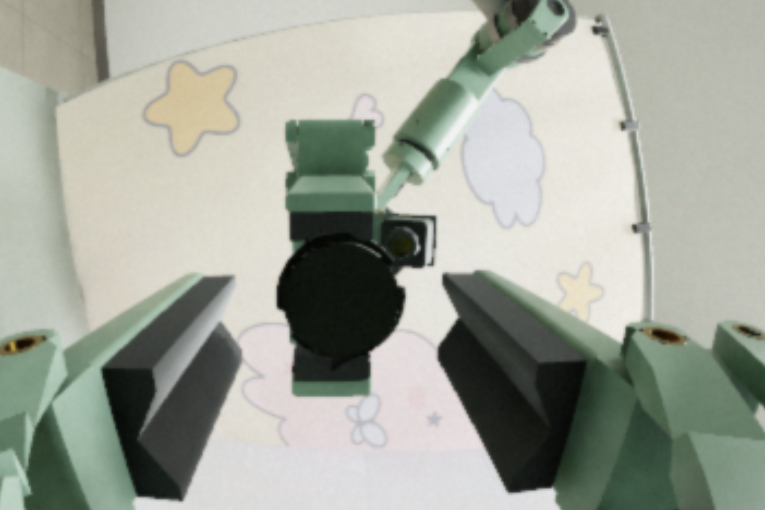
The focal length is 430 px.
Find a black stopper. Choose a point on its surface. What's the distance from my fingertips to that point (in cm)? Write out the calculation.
Where the fingertips would meet: pixel (340, 314), depth ≈ 10.1 cm
Black stopper: pixel (341, 280), depth ≈ 10.9 cm
Forward = object depth - fingertip depth = 10.9 - 10.1 = 0.8 cm
Right of the fingertips ≈ 0.0 cm
Down from the fingertips ≈ -0.9 cm
Straight-line distance = sqrt(forward^2 + right^2 + down^2) = sqrt(0.8^2 + 0.0^2 + (-0.9)^2) = 1.2 cm
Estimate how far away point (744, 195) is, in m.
1.10
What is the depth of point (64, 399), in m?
0.04
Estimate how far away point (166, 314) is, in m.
0.07
